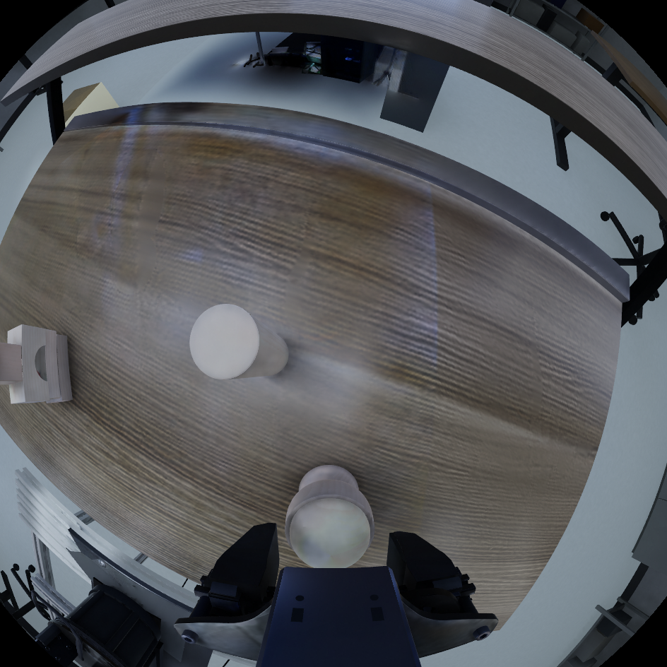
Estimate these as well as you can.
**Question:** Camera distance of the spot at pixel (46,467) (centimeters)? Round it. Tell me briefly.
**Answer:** Roughly 17 centimetres.

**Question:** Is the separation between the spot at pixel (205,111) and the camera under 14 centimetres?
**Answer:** No.

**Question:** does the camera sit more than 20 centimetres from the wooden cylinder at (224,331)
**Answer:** No.

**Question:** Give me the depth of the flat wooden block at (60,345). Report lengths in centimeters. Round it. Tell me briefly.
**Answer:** About 18 centimetres from the camera.

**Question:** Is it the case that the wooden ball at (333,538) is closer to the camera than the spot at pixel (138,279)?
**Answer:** Yes.

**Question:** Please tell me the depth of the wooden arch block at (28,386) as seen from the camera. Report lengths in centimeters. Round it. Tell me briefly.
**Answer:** 13 centimetres or so.

